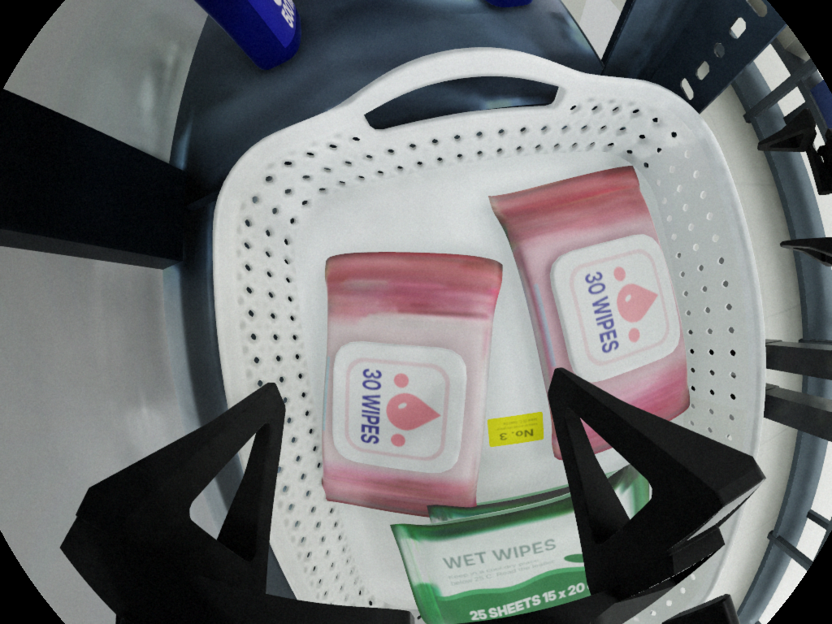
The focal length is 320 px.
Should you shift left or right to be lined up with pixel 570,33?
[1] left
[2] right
[2] right

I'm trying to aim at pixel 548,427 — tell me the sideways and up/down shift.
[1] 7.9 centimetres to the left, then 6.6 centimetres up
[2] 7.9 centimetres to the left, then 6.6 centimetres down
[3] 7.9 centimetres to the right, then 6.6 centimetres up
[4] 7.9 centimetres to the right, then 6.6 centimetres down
[4] 7.9 centimetres to the right, then 6.6 centimetres down

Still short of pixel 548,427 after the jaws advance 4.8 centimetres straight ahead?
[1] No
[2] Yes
[1] No

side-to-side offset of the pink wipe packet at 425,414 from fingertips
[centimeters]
0.6 centimetres to the right

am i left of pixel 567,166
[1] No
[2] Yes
[2] Yes

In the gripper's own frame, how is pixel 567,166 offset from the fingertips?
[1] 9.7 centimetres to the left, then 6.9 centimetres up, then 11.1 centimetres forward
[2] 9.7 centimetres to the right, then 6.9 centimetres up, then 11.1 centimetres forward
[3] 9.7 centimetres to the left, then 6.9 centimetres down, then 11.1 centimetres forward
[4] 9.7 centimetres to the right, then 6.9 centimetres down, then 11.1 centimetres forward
[2] 9.7 centimetres to the right, then 6.9 centimetres up, then 11.1 centimetres forward

